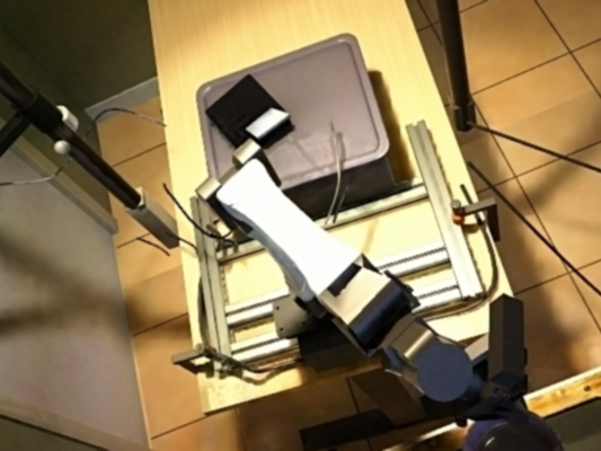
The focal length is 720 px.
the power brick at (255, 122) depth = 1.32m
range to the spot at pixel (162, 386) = 2.29m
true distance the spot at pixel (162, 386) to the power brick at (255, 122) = 1.25m
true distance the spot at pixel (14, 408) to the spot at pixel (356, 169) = 0.93m
